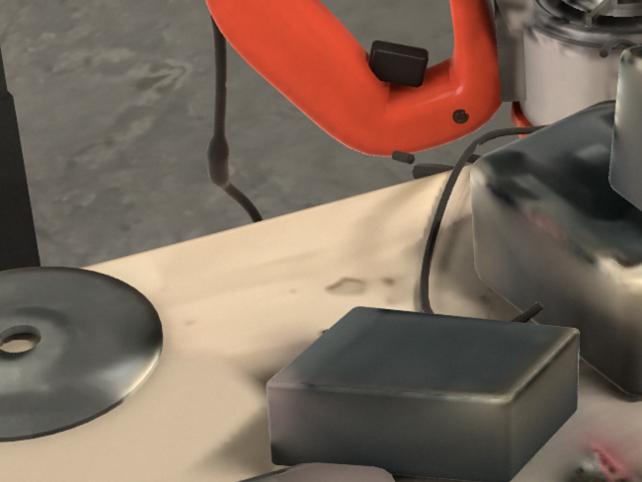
Question: Estimate the camera's range to the black cable at pixel (433, 169).
A: 0.90 m B: 0.46 m
Answer: A

Question: Which of the grinding disc at pixel (79, 327) and the black cord at pixel (219, 163) is at the front, depth-wise?
A: the grinding disc B: the black cord
Answer: A

Question: Give me the depth of pixel (53, 328).
A: 3.60 m B: 1.70 m C: 0.38 m D: 0.80 m
Answer: D

Question: What's the camera's distance to pixel (459, 168)?
A: 1.53 m B: 0.87 m
Answer: B

Question: What distance is there between the black cable at pixel (433, 169) and the grinding disc at pixel (79, 327)?
A: 0.17 m B: 0.27 m
Answer: A

Question: Work out how far pixel (387, 464) is from the camera's viewpoint.
A: 1.28 m B: 2.27 m C: 0.72 m D: 4.03 m
Answer: C

Question: Pixel (491, 216) is how far from the camera?
A: 5.89 m B: 3.01 m C: 0.79 m D: 1.54 m
Answer: C

Question: Does the gap between the lens and pixel (549, 417) exceed 1 m?
A: Yes B: No
Answer: B

